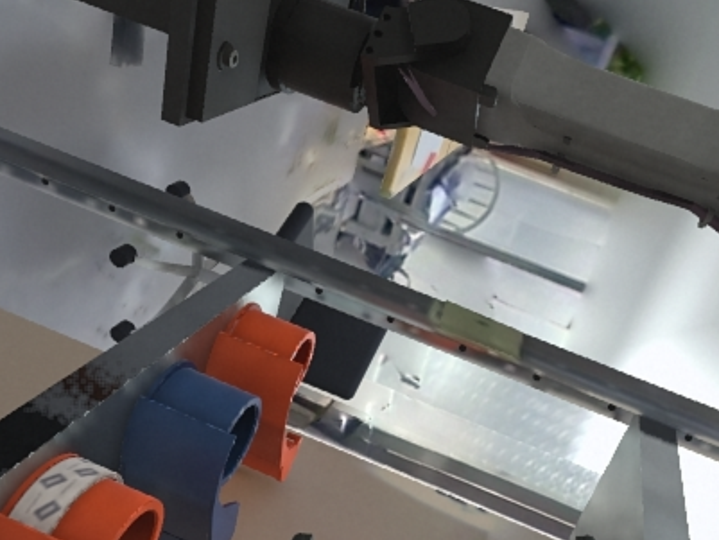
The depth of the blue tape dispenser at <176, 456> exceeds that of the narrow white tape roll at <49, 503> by 93 mm.
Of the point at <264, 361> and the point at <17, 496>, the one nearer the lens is the point at <17, 496>.
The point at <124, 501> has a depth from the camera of 418 mm.
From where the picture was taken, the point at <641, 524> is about 487 mm away.
